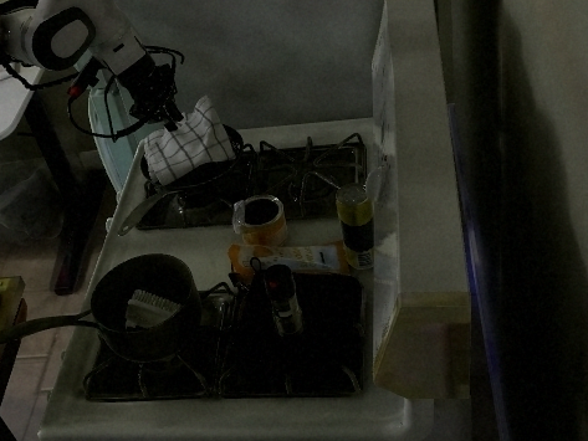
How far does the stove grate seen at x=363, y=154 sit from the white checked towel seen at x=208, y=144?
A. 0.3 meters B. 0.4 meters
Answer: A. 0.3 meters
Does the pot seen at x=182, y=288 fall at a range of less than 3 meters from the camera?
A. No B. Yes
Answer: B. Yes
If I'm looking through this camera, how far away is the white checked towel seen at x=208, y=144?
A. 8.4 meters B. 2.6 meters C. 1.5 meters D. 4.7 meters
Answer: C. 1.5 meters
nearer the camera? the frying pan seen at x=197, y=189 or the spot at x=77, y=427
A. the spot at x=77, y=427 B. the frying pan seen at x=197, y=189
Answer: A. the spot at x=77, y=427
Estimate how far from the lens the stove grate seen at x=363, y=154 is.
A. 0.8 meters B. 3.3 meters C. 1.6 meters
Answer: C. 1.6 meters
